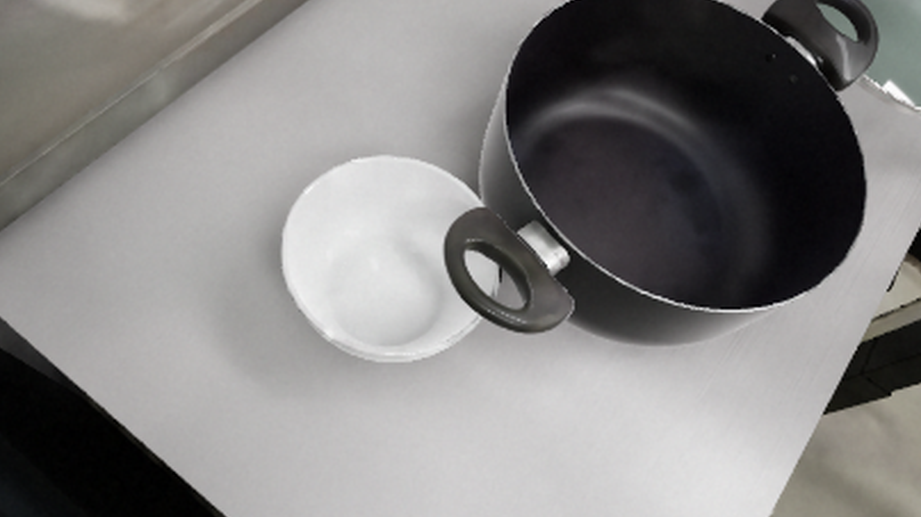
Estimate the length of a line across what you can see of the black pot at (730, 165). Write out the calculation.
True size: about 25.6 cm
Edge pixels: (483, 147), (866, 175)
Size in pixels = sqrt((866 - 483)^2 + (175 - 147)^2) = 384 px
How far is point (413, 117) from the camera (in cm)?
49.6
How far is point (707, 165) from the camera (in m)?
0.518
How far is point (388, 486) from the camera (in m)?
0.397
